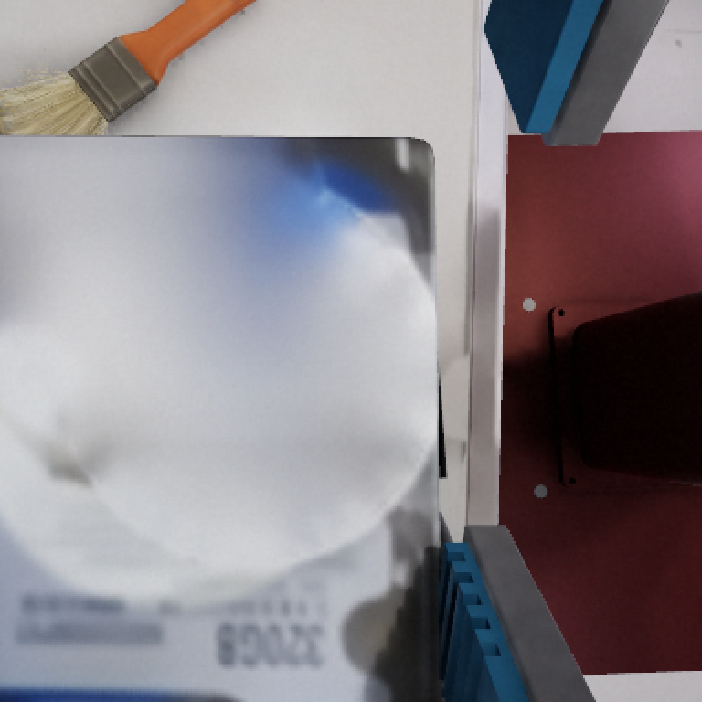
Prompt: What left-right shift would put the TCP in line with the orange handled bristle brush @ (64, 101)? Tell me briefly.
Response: 7 centimetres to the left, approximately.

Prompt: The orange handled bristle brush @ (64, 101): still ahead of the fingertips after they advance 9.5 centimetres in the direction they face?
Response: Yes.

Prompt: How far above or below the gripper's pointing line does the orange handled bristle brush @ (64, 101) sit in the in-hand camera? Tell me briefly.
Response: A correction of 5 centimetres up.

